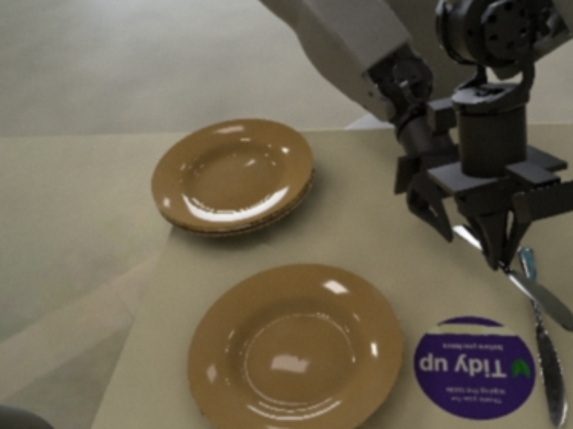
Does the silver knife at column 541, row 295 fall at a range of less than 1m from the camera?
yep

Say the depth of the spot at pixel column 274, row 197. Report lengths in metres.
0.737

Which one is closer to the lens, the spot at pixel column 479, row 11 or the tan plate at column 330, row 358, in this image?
spot at pixel column 479, row 11

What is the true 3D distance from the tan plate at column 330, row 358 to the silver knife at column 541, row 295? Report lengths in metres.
0.224

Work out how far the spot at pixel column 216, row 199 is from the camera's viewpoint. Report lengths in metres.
0.777

